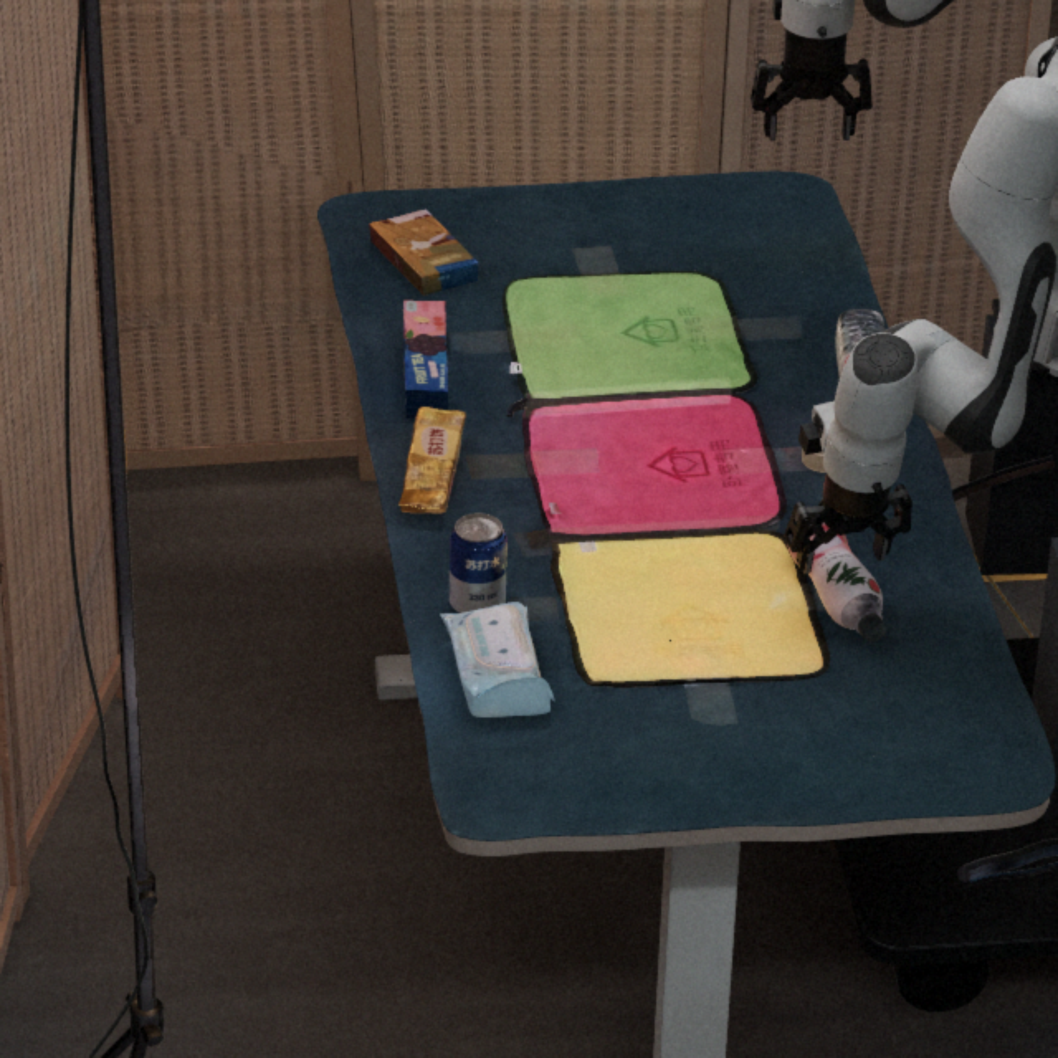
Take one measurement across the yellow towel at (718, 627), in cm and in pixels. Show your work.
Physical size ~ 29.7 cm
Edges: (567, 626), (822, 628)
Size in pixels = sqrt((822 - 567)**2 + (628 - 626)**2) = 255 px
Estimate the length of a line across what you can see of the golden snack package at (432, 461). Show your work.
Physical size ~ 5.9 cm
Edges: (408, 457), (456, 465)
Size in pixels = sqrt((456 - 408)**2 + (465 - 457)**2) = 49 px
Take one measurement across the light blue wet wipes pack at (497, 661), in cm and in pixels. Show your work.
Physical size ~ 9.0 cm
Edges: (459, 673), (535, 651)
Size in pixels = sqrt((535 - 459)**2 + (673 - 651)**2) = 79 px
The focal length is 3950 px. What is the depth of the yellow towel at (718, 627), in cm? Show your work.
Depth = focal length * physical size / size in pixels = 3950 * 29.7 / 255 = 460.1 cm
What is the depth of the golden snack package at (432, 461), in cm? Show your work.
Depth = focal length * physical size / size in pixels = 3950 * 5.9 / 49 = 475.6 cm
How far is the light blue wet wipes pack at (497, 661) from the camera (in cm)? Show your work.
Depth = focal length * physical size / size in pixels = 3950 * 9.0 / 79 = 450.0 cm
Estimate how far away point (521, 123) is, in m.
5.682
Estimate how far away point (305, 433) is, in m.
5.995
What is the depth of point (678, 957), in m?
4.629
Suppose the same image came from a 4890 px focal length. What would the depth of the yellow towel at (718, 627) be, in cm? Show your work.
Depth = focal length * physical size / size in pixels = 4890 * 29.7 / 255 = 569.5 cm
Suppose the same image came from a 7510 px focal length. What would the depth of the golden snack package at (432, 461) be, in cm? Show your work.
Depth = focal length * physical size / size in pixels = 7510 * 5.9 / 49 = 904.3 cm
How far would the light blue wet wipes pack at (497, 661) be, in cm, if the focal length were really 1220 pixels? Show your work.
Depth = focal length * physical size / size in pixels = 1220 * 9.0 / 79 = 139.0 cm
